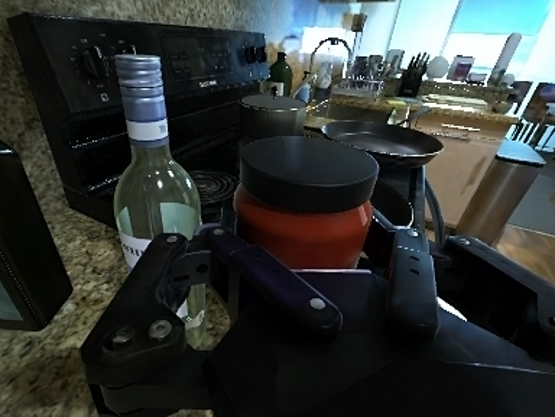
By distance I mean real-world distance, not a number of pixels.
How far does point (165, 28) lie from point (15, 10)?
25.8cm

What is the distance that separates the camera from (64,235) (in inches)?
18.14

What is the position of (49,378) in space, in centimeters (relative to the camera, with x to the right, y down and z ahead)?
(-24.6, 18.3, 27.0)

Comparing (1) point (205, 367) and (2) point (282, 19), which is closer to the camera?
(1) point (205, 367)

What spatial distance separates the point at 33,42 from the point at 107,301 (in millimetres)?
389

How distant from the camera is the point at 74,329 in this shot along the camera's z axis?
319 mm

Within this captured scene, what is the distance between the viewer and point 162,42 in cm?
55.9

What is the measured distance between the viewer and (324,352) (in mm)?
69

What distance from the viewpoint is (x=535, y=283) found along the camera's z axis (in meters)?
0.100

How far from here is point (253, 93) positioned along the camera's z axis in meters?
1.009

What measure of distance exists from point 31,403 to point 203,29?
30.24 inches

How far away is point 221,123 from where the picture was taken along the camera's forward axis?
84.6cm

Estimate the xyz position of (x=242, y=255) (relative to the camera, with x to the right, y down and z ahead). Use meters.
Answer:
(-0.012, 0.016, 0.092)

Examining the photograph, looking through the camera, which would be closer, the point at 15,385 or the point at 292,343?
the point at 292,343

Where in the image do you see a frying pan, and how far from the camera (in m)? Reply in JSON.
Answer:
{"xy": [424, 148], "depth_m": 0.842}

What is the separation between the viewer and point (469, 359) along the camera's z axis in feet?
0.237

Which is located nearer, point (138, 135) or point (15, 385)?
point (138, 135)

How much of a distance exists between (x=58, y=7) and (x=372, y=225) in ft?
2.033
